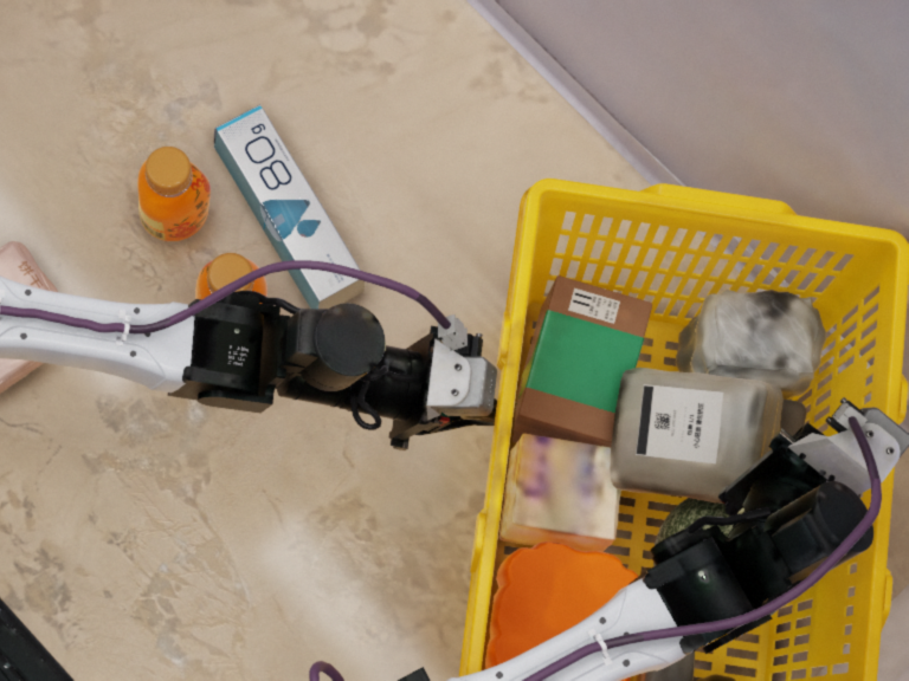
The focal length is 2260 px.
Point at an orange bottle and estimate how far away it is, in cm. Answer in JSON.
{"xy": [173, 216], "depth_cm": 201.5}
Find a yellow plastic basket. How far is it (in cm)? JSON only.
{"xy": [769, 226], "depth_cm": 185.0}
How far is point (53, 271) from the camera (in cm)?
206.7
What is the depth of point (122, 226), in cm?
208.0
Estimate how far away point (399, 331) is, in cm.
206.3
